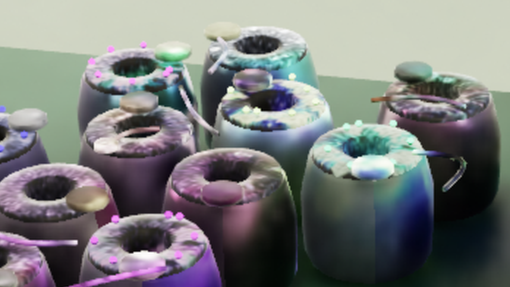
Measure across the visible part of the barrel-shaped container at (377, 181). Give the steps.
True span ~ 6.4 cm
Endpoints: (339, 279), (399, 128)
Apparent span = sqrt((399 - 339)**2 + (279 - 128)**2) = 162 px
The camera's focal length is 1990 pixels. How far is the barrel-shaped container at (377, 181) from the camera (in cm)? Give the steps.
Distance from the camera = focal length * true span / apparent span = 1990 * 6.4 / 162 = 78.6 cm
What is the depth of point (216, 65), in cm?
83.5
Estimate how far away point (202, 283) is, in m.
0.703
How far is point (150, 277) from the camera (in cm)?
68.7
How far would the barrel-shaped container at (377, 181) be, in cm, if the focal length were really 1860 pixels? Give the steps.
Distance from the camera = focal length * true span / apparent span = 1860 * 6.4 / 162 = 73.5 cm
